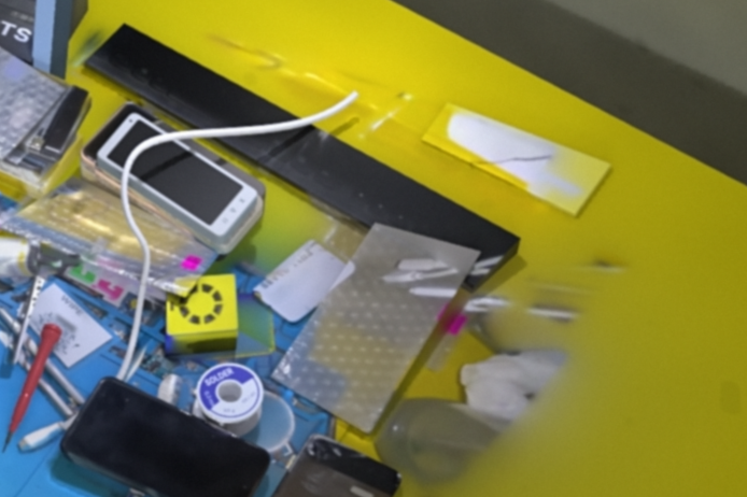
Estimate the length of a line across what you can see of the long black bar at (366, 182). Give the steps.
Real span ≈ 6.2 cm
Endpoints: (345, 220), (379, 161)
Span in the image = √((379 - 345)² + (220 - 161)²) = 68 px
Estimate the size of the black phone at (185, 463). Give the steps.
Real span ≈ 16.0 cm
Endpoints: (78, 412), (253, 495)
Span in the image = √((253 - 78)² + (495 - 412)²) = 194 px
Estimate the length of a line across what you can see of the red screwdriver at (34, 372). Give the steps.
Real span ≈ 11.8 cm
Endpoints: (3, 452), (54, 324)
Span in the image = √((54 - 3)² + (452 - 324)²) = 138 px
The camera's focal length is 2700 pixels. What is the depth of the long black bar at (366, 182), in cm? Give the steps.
Depth = focal length × real span / span in the image = 2700 × 6.2 / 68 = 246.2 cm
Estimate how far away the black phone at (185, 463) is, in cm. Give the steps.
Depth = focal length × real span / span in the image = 2700 × 16.0 / 194 = 222.7 cm
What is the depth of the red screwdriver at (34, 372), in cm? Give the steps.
Depth = focal length × real span / span in the image = 2700 × 11.8 / 138 = 230.9 cm
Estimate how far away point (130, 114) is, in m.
2.363
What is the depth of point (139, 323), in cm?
227.0
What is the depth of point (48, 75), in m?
2.353
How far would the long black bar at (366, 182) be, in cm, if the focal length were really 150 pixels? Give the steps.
Depth = focal length × real span / span in the image = 150 × 6.2 / 68 = 13.7 cm
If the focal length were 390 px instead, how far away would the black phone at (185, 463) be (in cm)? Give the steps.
Depth = focal length × real span / span in the image = 390 × 16.0 / 194 = 32.2 cm
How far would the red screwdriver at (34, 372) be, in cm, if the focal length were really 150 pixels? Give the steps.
Depth = focal length × real span / span in the image = 150 × 11.8 / 138 = 12.8 cm
